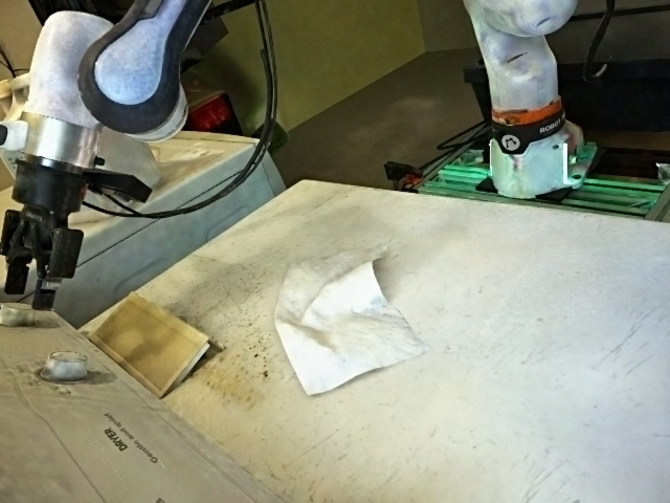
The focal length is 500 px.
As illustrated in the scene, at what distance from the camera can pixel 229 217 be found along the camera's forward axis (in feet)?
3.359

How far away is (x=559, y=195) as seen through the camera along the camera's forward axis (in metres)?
0.888

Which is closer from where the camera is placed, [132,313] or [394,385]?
[394,385]

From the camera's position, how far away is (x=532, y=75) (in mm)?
814

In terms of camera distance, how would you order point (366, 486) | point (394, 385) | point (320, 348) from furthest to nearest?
point (320, 348)
point (394, 385)
point (366, 486)

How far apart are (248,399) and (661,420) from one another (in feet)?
1.237

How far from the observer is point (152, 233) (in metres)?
0.916

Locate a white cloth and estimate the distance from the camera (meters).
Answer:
(342, 304), 0.610 meters

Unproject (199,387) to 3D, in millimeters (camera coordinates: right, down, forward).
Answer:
(-156, 156, 576)

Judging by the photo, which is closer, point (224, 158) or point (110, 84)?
point (110, 84)

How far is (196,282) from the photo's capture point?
30.90 inches

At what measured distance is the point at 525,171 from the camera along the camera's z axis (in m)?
0.900

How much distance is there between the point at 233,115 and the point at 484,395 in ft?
6.444

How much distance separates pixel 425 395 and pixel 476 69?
2.962ft

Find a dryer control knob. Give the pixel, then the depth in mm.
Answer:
(13, 310), 598 mm

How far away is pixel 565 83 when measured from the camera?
40.75 inches

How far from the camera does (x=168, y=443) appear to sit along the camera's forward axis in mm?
403

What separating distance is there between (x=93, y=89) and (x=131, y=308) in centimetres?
33.9

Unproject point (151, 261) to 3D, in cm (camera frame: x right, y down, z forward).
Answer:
(-33.9, 1.8, 92.5)
